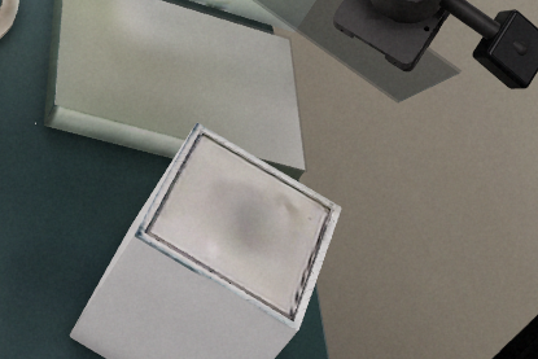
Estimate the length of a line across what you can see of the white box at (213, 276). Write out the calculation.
True size ≈ 13.4 cm
Edge pixels: (129, 227), (299, 327)
Apparent size = √((299 − 129)² + (327 − 227)²) = 197 px
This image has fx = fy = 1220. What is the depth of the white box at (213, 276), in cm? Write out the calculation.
Depth = focal length × true size / apparent size = 1220 × 13.4 / 197 = 83.0 cm
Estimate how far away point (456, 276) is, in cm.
227.5
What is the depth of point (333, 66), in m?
2.556
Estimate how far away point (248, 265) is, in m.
0.839
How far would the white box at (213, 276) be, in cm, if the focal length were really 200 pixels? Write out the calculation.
Depth = focal length × true size / apparent size = 200 × 13.4 / 197 = 13.6 cm
